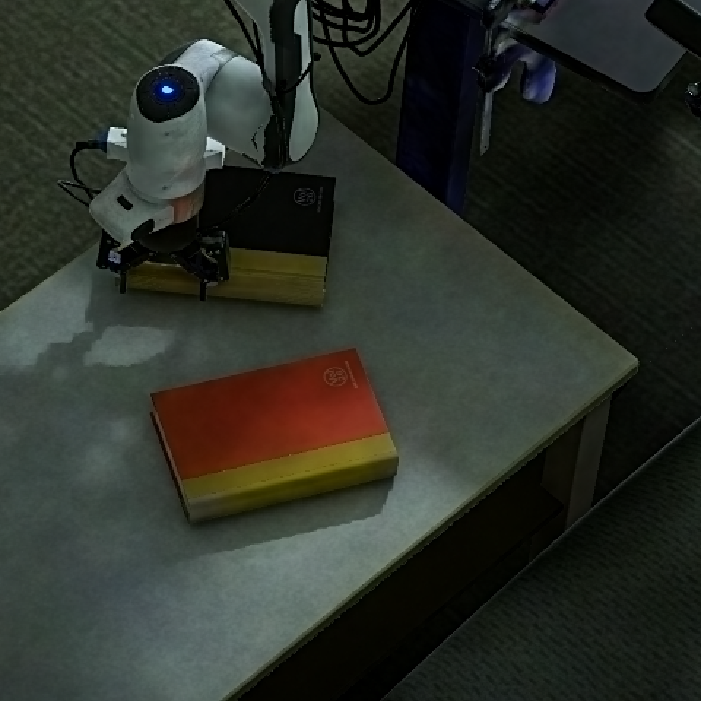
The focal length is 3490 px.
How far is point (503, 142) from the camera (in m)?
4.819
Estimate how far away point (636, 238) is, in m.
4.734
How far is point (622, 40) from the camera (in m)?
3.956
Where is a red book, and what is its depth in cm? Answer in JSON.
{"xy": [200, 430], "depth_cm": 388.9}
